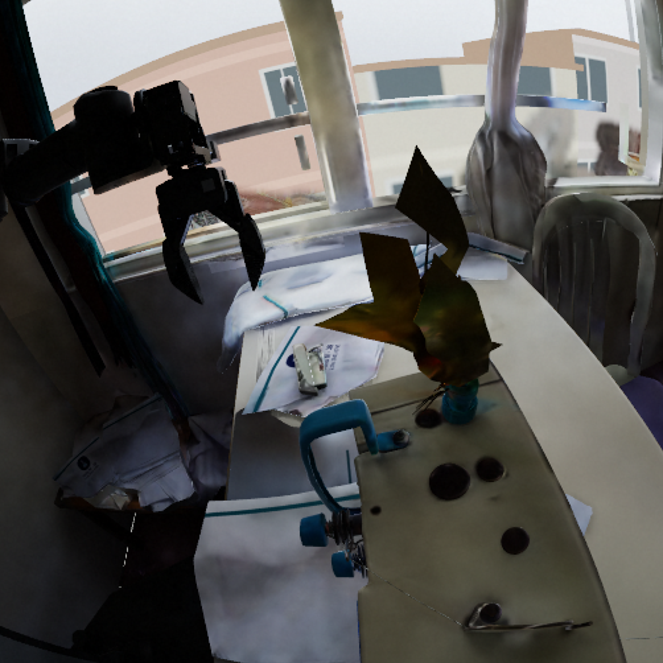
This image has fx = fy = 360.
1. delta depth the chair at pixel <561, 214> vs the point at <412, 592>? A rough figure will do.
23 inches.
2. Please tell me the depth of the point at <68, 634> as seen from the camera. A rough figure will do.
22 inches.
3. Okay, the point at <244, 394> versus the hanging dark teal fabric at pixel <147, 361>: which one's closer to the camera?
The point at <244, 394>.
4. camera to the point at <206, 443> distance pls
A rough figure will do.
33 inches.
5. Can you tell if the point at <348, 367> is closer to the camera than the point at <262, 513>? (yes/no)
No.
